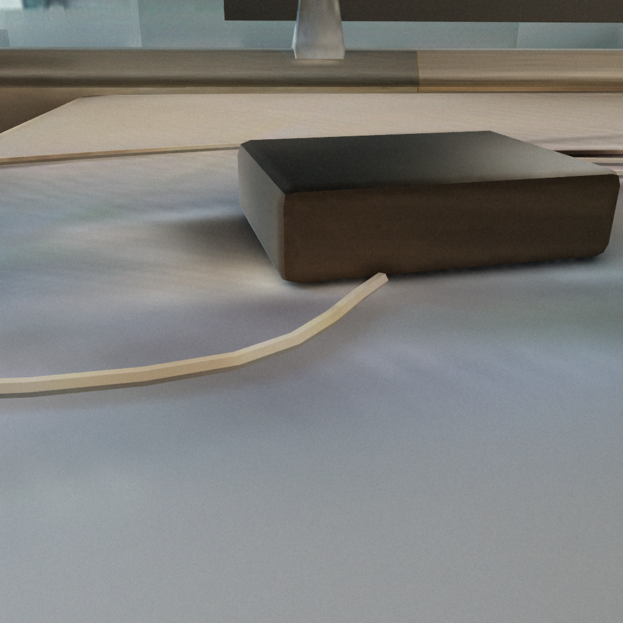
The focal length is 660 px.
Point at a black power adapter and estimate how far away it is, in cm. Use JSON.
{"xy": [362, 222], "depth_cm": 18.0}
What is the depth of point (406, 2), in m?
0.675
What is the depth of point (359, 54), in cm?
66.7
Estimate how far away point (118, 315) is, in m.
0.167
